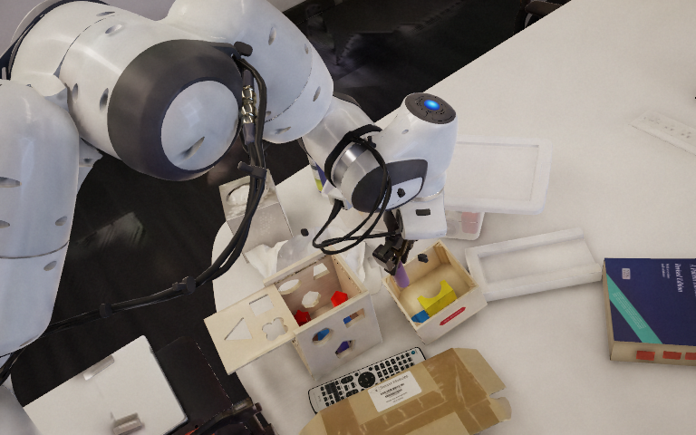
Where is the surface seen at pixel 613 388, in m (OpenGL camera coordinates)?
(0.415, -0.266, -0.986)

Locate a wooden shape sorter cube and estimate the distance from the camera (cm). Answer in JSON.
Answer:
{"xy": [325, 362], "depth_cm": 108.0}

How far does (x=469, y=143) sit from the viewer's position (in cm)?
127.5

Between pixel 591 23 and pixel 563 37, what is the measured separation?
0.098 m

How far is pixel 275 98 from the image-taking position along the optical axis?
0.573 meters

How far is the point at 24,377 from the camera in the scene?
7.227 feet

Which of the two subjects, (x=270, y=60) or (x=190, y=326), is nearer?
(x=270, y=60)

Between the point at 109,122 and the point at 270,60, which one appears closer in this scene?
the point at 109,122

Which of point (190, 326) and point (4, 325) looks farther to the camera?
point (190, 326)

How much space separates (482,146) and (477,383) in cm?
50.2

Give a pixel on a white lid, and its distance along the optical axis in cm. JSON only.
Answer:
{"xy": [556, 249], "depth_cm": 117.8}

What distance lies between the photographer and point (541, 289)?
44.54 inches

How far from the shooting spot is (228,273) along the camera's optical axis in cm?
131.9

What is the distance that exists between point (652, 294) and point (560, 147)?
45.6 cm

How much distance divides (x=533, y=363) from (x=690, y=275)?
299mm

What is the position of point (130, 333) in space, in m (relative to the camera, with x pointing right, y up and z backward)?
(-0.776, -0.411, -2.252)

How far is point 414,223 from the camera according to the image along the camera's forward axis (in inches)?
34.69

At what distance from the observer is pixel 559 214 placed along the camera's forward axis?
1.258 m

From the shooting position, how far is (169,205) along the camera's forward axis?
8.906 feet
